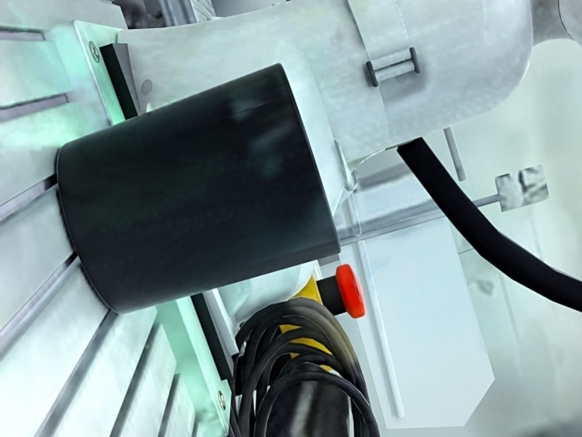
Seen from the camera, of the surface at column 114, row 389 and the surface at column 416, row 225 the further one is the surface at column 416, row 225.
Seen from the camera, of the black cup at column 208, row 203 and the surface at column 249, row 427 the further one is the surface at column 249, row 427.
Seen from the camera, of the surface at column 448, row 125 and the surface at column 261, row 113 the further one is the surface at column 448, row 125.
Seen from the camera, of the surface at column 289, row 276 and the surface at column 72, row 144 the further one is the surface at column 289, row 276.
